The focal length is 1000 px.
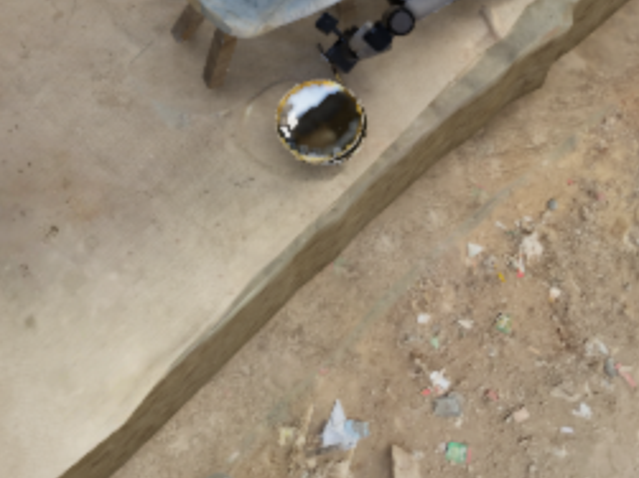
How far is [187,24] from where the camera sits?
2.449 m

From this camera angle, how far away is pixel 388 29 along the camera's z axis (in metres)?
2.258

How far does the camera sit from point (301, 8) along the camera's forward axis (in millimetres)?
2258

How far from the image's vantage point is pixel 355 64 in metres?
2.394

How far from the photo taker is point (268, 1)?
7.323 ft

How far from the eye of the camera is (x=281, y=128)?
7.867 ft

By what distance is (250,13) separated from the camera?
7.252ft

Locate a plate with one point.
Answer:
[334, 108]

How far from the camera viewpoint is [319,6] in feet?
7.481
